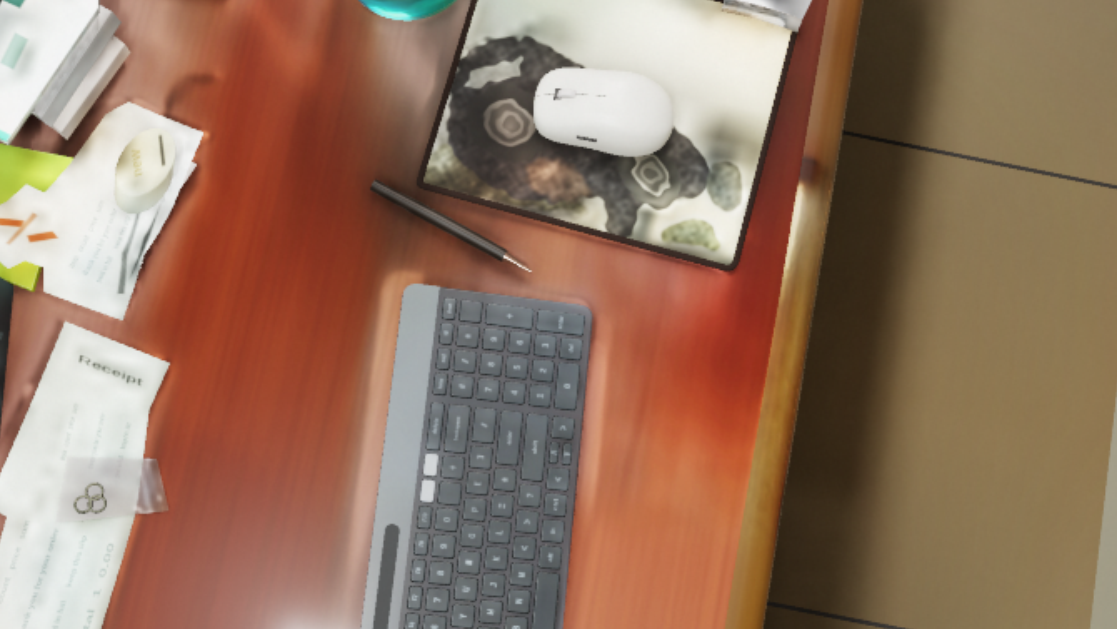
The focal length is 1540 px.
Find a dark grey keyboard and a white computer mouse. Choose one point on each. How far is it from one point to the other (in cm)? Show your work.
Dark grey keyboard: at (465, 531), depth ≈ 105.6 cm
White computer mouse: at (592, 102), depth ≈ 111.1 cm
Offset across the image ≈ 31.6 cm
Depth offset = 111.1 − 105.6 = 5.5 cm
Distance = √(offset across the image² + depth offset²) = √(31.6² + 5.5²) = 32.1 cm
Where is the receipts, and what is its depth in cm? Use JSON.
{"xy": [95, 394], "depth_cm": 107.6}
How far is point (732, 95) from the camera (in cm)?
115.4
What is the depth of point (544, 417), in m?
1.08
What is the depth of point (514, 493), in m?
1.07
